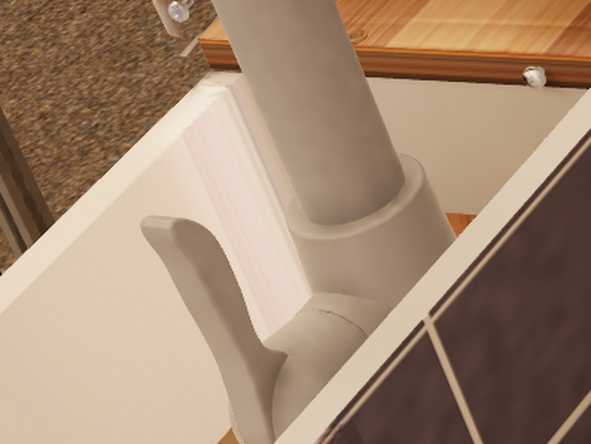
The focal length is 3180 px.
- How far is the point at [194, 306] from me, looking through this camera, in m? Return JSON.
- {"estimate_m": 0.70}
- Does the camera see the point at [11, 32] from a shorter distance than the point at [484, 93]? Return JSON.
- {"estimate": false}
- Given the point at [81, 90] and the point at [2, 192], return the one farther from the camera. Return JSON.
- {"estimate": "point at [81, 90]"}
- Tell me how far it is between the point at [145, 35] and the point at [194, 306]. (Unit: m) Return JSON.
- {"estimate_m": 1.58}
- How far away from the viewer does the point at [145, 35] sit, in m? Return JSON.
- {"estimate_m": 2.28}
- Estimate the camera's range to the point at [37, 58]. (Unit: m) Return JSON.
- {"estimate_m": 2.31}
